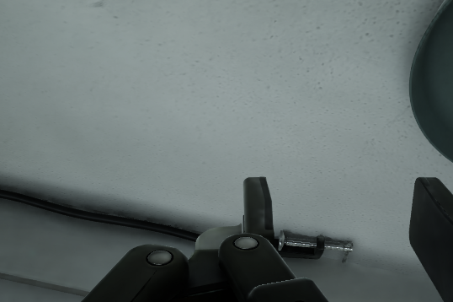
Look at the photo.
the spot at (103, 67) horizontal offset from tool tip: 14 cm left
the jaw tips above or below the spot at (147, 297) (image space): above
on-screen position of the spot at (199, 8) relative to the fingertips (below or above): above
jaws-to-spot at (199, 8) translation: 6 cm left; 2 cm up; 28 cm forward
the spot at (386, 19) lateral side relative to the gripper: right
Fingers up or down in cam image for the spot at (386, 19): up
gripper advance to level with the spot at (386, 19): 26 cm
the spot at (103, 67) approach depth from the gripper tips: 34 cm
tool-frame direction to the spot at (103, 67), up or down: down
